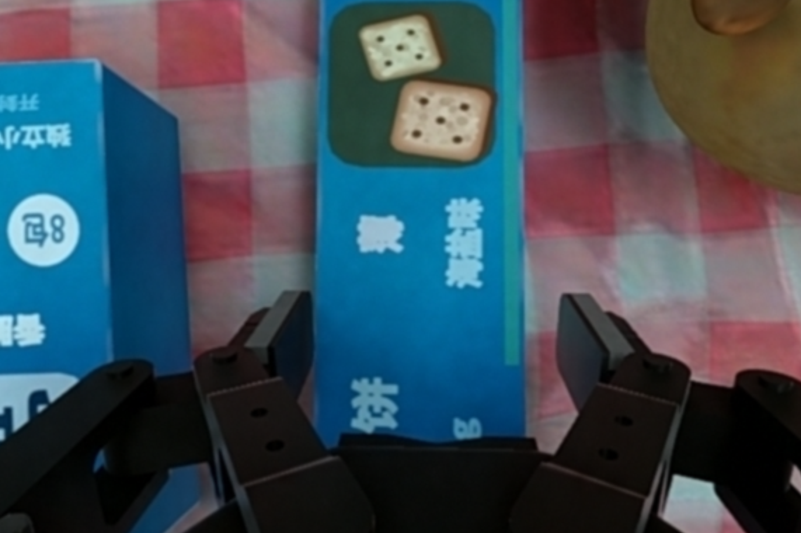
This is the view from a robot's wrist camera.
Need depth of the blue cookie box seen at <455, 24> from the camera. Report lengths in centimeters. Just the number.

14.4

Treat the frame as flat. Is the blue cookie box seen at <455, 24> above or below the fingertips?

above

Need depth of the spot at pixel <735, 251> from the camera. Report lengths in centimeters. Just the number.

18.4

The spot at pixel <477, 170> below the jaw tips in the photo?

no

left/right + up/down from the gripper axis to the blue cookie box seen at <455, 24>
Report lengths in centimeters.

right 0.4 and up 7.7

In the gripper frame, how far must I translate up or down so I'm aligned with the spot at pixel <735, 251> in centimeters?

up 1.1

